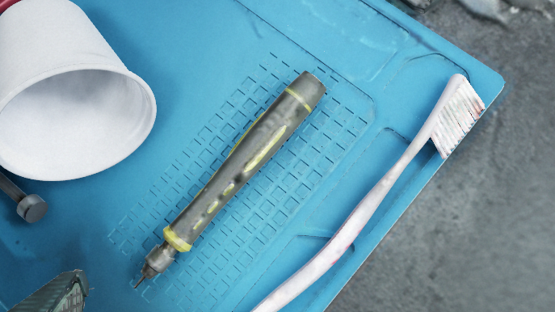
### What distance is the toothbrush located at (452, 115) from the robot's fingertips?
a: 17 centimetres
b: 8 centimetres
a

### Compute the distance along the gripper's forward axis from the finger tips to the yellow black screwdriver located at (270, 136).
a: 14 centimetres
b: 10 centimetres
a

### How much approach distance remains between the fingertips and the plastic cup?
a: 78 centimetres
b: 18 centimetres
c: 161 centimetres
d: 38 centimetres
b

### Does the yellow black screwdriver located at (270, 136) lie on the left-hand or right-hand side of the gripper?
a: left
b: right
a

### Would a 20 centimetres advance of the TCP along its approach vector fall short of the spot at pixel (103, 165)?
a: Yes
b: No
b

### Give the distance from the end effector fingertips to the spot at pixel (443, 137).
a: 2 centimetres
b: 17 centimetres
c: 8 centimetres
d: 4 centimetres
b

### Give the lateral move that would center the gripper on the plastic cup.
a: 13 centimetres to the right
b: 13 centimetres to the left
b

